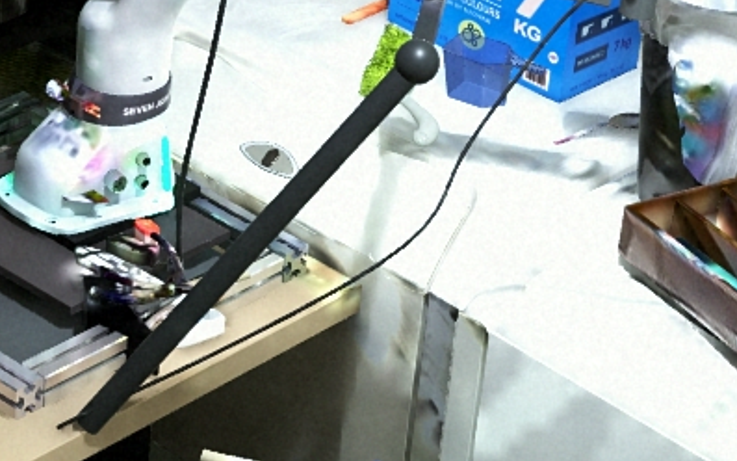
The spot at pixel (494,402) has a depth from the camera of 3.43 m.
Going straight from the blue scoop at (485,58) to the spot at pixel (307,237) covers 0.33 m.
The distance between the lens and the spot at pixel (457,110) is 3.65 m.
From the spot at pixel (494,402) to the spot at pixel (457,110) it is 0.41 m.
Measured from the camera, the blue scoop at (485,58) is 3.69 m away.
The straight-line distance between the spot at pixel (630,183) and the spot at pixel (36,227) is 0.70 m.
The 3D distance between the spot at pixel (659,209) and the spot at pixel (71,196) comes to 0.68 m.
